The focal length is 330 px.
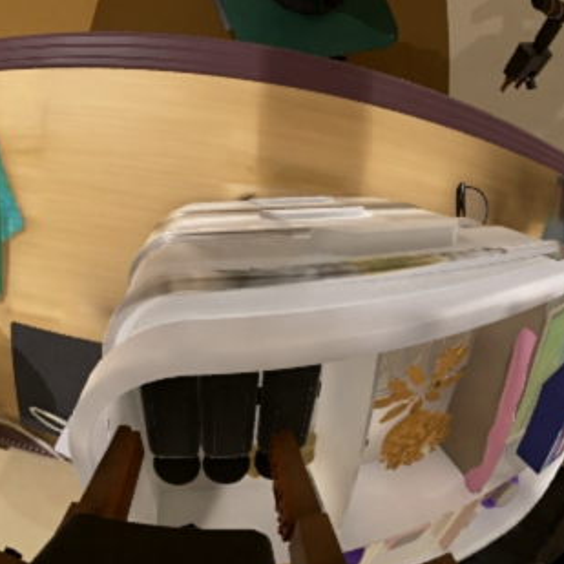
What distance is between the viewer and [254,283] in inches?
4.18

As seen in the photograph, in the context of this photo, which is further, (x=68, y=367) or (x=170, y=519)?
(x=68, y=367)

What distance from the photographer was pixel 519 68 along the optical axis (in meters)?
0.528

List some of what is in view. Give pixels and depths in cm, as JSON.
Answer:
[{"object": "blue paper clip box", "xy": [544, 407], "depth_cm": 12.2}, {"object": "black rounded slab", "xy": [219, 398], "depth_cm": 9.2}]

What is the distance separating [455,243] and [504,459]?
0.424 feet

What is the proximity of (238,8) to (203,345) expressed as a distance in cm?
87.8

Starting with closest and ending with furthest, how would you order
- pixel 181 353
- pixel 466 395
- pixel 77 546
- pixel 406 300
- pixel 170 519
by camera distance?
1. pixel 77 546
2. pixel 181 353
3. pixel 406 300
4. pixel 170 519
5. pixel 466 395

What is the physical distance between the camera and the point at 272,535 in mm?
118

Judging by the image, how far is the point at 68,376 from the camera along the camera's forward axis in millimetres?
311

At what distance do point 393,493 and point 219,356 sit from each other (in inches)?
5.29

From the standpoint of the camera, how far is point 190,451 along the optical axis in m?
0.100

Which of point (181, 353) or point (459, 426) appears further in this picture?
point (459, 426)

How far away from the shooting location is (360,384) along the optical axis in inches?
3.73

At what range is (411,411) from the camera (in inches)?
5.77

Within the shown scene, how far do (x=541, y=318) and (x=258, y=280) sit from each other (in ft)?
0.368

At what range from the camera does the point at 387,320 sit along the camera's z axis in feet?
0.264

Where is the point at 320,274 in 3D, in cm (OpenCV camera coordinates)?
(1.3, -0.2, 10.9)

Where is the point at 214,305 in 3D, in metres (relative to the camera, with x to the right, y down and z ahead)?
(-0.021, 0.008, 0.104)
